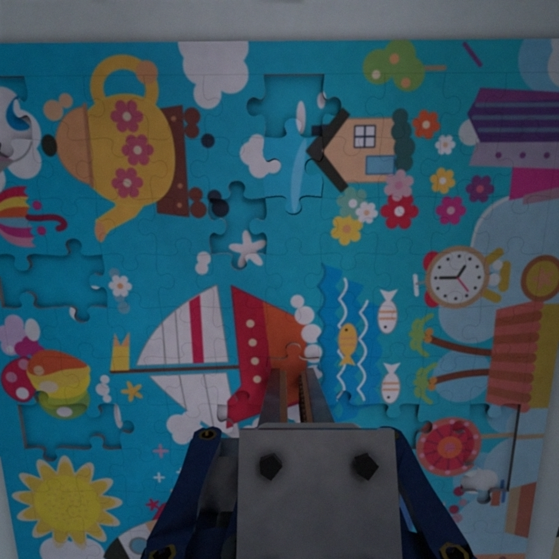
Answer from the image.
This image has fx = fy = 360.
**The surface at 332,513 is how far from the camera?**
around 6 cm

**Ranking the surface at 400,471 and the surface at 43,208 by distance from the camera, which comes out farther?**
the surface at 43,208

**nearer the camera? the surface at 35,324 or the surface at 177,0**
the surface at 177,0

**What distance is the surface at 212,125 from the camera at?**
around 17 cm

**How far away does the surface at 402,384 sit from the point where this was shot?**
around 19 cm

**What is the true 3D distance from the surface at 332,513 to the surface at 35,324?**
around 19 cm

